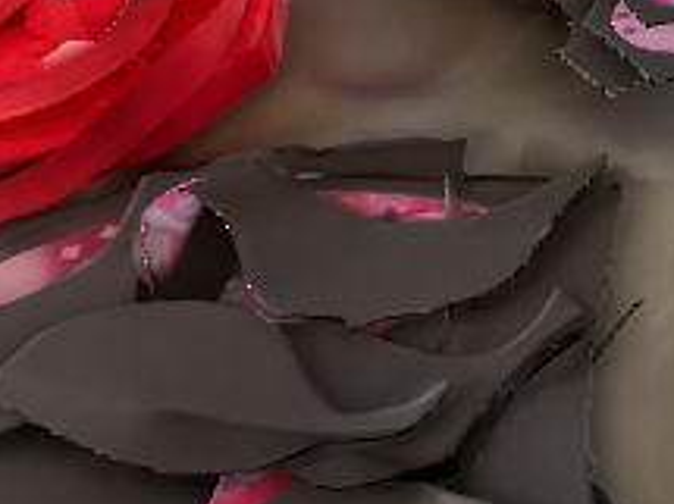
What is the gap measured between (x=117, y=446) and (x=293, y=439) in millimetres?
47

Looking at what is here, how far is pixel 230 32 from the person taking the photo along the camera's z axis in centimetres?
40.8

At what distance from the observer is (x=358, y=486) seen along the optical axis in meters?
0.283

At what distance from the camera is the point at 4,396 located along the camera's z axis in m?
0.328

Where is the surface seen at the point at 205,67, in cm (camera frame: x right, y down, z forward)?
(-4.6, -6.9, 39.5)

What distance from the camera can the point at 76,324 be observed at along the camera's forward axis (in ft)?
1.120

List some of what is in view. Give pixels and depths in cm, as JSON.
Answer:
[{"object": "curved grey offcut", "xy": [280, 264], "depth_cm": 33.9}]

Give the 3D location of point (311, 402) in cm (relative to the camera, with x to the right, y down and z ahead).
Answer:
(-0.5, 4.1, 30.2)

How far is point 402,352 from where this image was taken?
311 mm

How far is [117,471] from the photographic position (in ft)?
1.024

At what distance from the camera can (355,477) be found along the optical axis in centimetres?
28.4

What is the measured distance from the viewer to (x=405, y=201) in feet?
1.167
